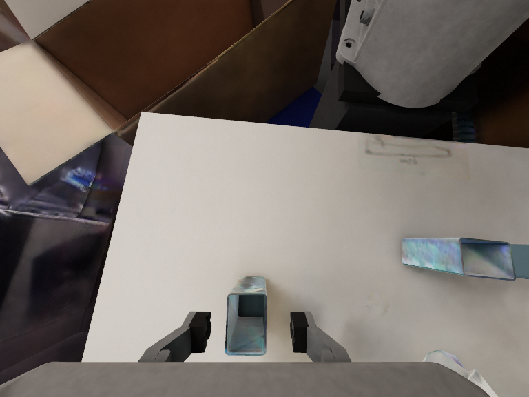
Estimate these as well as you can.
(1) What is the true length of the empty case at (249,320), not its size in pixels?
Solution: ~0.070 m
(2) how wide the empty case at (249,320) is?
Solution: ~0.030 m
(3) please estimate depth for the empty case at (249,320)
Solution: ~0.196 m
